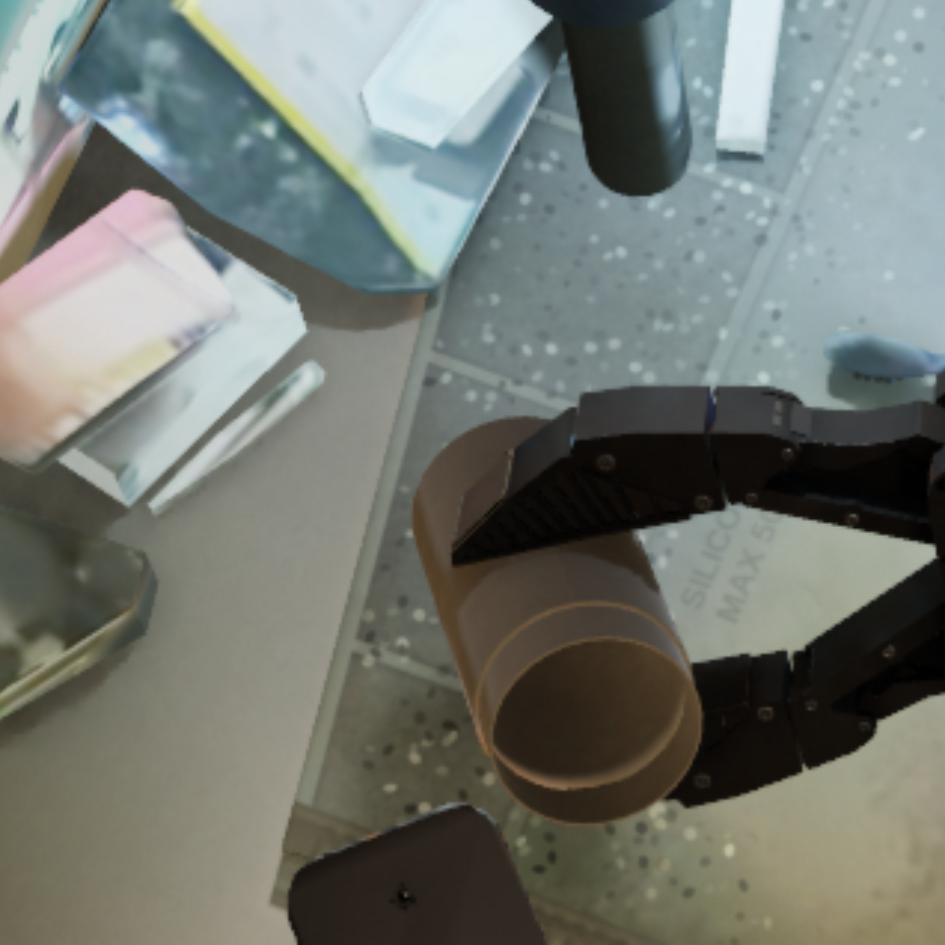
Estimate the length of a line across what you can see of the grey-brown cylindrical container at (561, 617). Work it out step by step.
Real size ≈ 5.7 cm
Edge pixels: (454, 661), (656, 580)
Apparent size = √((656 − 454)² + (661 − 580)²) = 218 px
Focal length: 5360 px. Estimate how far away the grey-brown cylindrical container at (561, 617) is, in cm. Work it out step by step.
Distance = focal length × real size ÷ apparent size = 5360 × 5.7 ÷ 218 = 140.1 cm
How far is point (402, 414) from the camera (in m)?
1.555
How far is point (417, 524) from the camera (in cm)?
146.7
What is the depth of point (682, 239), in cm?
157.4
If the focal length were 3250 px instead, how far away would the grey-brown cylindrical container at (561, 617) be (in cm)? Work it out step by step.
Distance = focal length × real size ÷ apparent size = 3250 × 5.7 ÷ 218 = 85.0 cm
